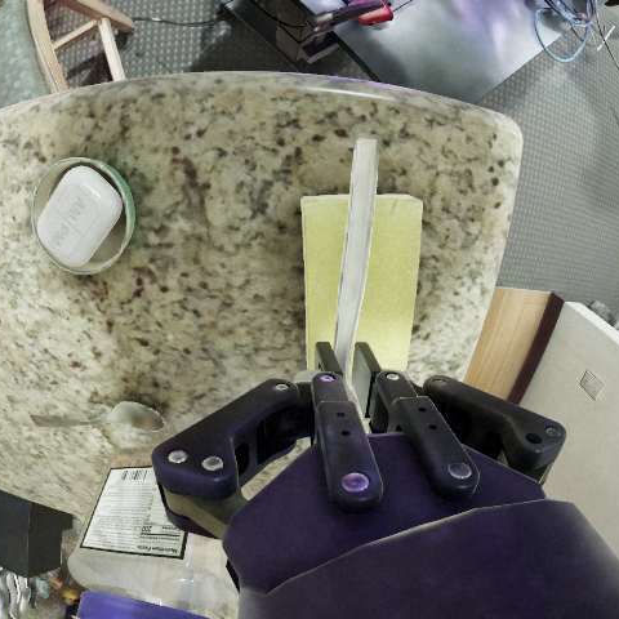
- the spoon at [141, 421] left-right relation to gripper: left
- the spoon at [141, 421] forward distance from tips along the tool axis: 72 millimetres
